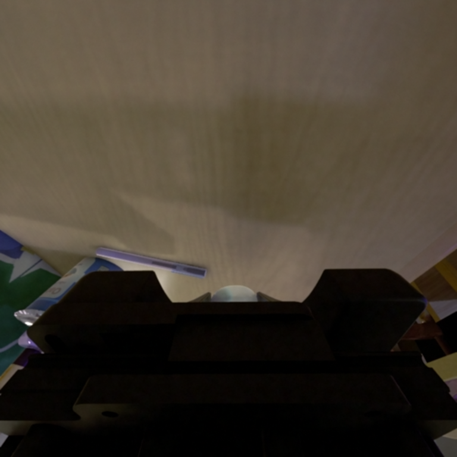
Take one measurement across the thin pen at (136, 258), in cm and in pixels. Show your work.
True size ≈ 9.8 cm
Edge pixels: (95, 250), (171, 266)
Size in pixels = sqrt((171 - 95)^2 + (266 - 250)^2) = 78 px
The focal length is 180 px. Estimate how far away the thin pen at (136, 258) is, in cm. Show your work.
Depth = focal length * true size / size in pixels = 180 * 9.8 / 78 = 22.6 cm
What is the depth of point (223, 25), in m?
0.091
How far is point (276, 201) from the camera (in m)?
0.150
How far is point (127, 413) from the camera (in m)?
0.028
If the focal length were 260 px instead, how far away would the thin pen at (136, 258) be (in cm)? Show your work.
Depth = focal length * true size / size in pixels = 260 * 9.8 / 78 = 32.7 cm
